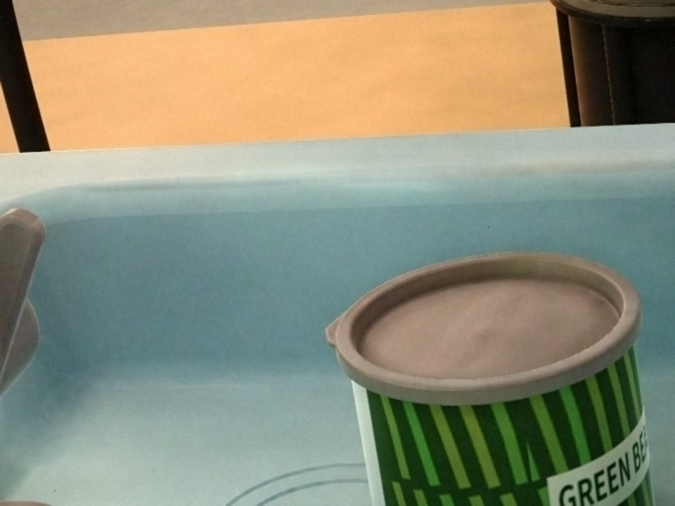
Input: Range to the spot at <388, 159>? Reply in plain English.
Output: Close to 61.8 cm.
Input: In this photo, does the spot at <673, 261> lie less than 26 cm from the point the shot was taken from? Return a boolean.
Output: False
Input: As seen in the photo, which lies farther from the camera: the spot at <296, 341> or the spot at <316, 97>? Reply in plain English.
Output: Probably the spot at <316, 97>.
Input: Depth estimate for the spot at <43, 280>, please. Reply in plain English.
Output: I'd estimate 63.5 cm.
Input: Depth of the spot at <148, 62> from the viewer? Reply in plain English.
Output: That's 113.9 cm.
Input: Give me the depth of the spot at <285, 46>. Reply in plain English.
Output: Around 113.1 cm.
